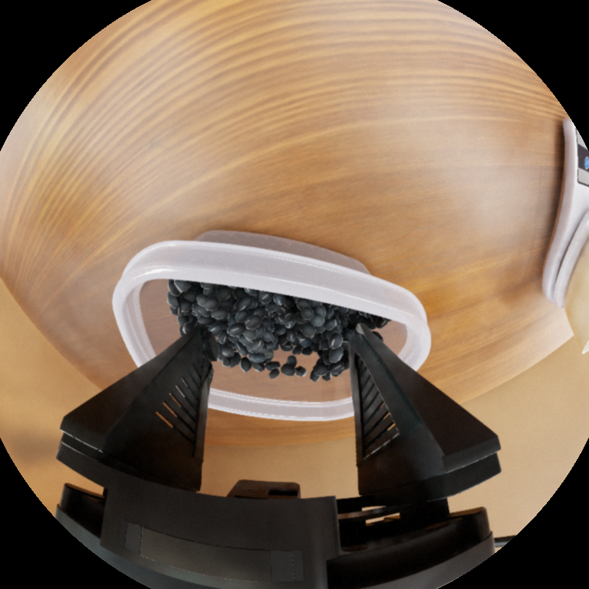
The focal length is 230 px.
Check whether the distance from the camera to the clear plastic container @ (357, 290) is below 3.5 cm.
Nope
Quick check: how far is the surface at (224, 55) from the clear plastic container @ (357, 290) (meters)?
About 0.144 m.
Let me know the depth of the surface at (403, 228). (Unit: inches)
Depth: 5.4 in.
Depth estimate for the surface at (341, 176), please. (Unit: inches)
Maybe 4.7 in.
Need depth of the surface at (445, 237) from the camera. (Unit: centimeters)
About 13.9 cm.
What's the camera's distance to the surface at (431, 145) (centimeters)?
Roughly 10.0 cm.
